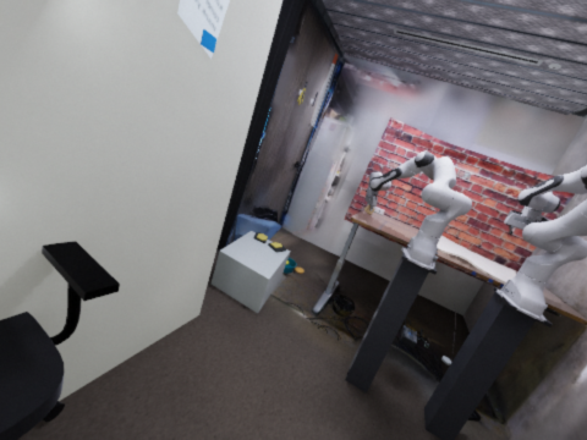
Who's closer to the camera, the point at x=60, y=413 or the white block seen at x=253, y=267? the point at x=60, y=413
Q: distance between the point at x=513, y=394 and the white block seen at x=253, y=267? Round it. 2.0 m
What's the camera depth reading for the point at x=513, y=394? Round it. 1.4 m
